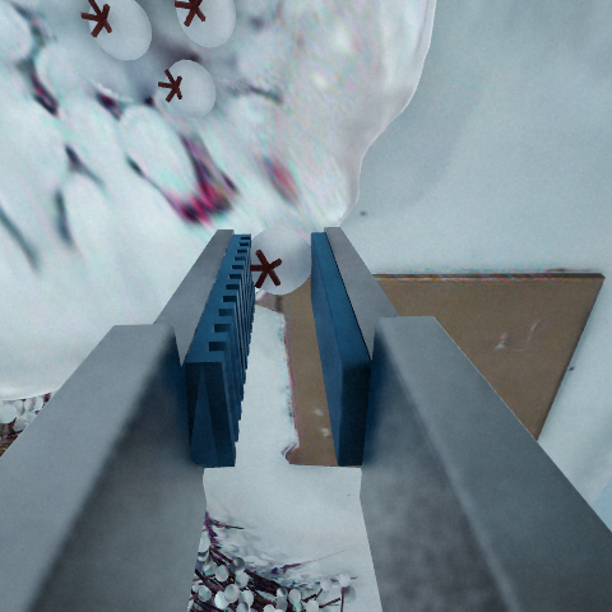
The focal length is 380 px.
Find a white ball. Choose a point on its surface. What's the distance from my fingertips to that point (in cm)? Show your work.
Where the fingertips would meet: at (280, 265), depth ≈ 8.6 cm
White ball: at (120, 28), depth ≈ 9.4 cm
Forward = object depth − fingertip depth = 9.4 − 8.6 = 0.8 cm
Right of the fingertips ≈ -4.0 cm
Down from the fingertips ≈ -5.9 cm
Straight-line distance = √(forward² + right² + down²) = √(0.8² + (-4.0)² + (-5.9)²) = 7.2 cm
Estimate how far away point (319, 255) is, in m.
0.069
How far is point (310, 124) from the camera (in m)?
0.111
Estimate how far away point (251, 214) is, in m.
0.111
